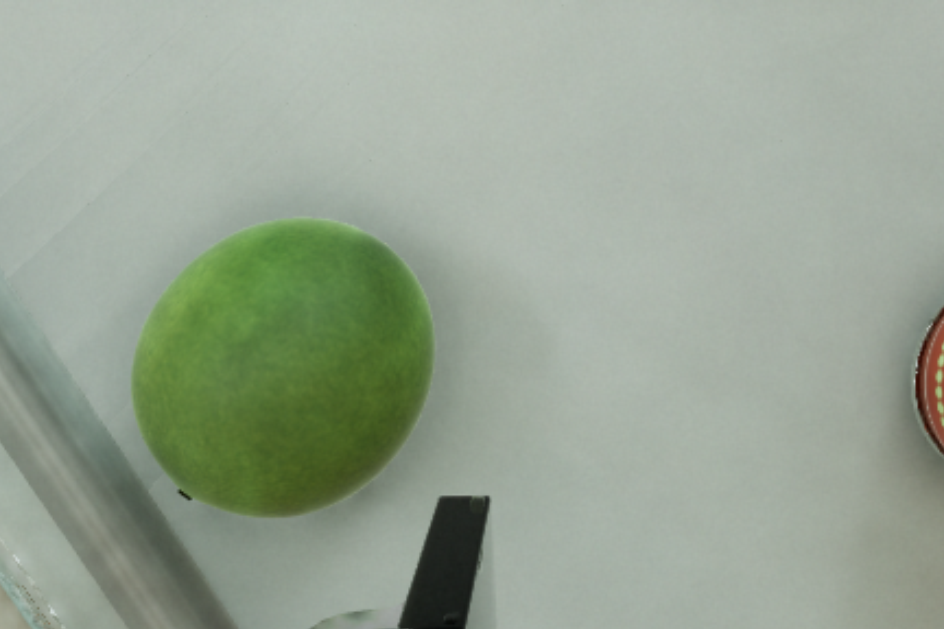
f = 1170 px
Determine the physical width of the green lime located at (x=309, y=422).
~5.7cm
From this vantage point, how far off is the green lime located at (x=309, y=422)?
~21.6cm
